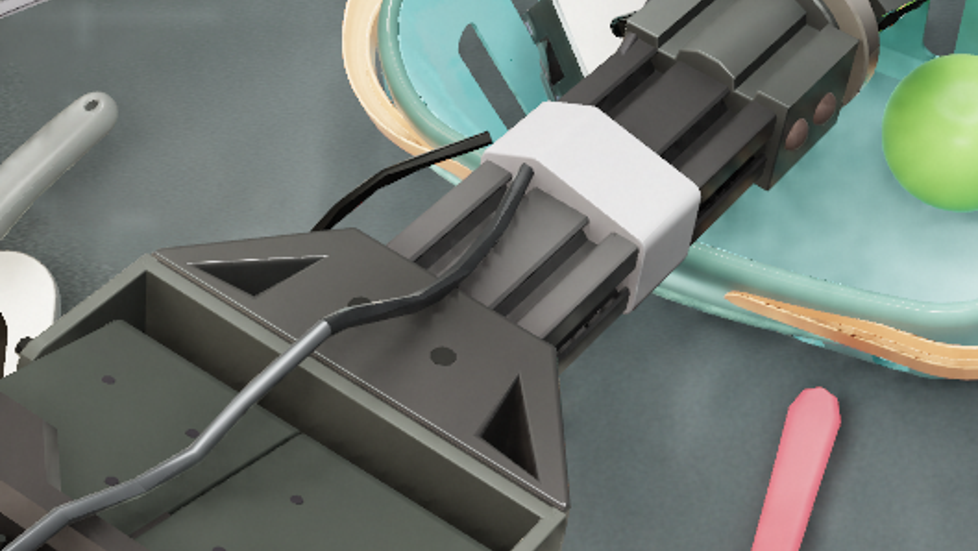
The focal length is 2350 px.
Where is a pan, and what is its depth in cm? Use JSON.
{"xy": [45, 167], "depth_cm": 78.7}
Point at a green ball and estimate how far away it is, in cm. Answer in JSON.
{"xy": [943, 154], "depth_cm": 79.6}
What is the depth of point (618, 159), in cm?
50.2
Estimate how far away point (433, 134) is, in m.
0.718
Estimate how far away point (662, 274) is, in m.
0.508
